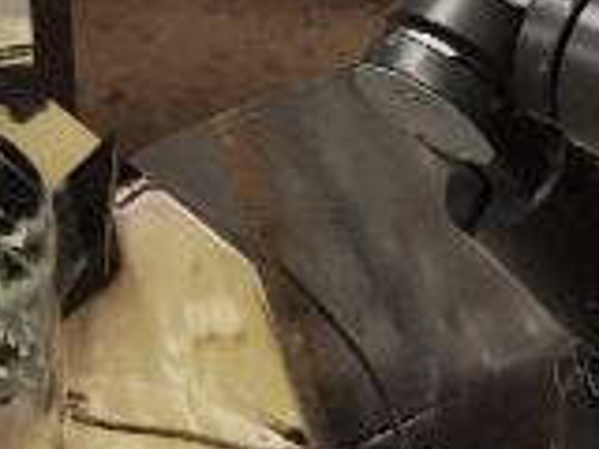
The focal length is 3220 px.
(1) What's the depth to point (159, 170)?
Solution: 2.85 metres
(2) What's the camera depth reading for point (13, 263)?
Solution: 2.32 metres
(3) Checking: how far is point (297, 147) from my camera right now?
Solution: 2.88 metres
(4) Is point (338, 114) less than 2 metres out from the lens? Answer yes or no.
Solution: no
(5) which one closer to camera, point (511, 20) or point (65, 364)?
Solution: point (511, 20)
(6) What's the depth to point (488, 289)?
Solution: 2.71 metres
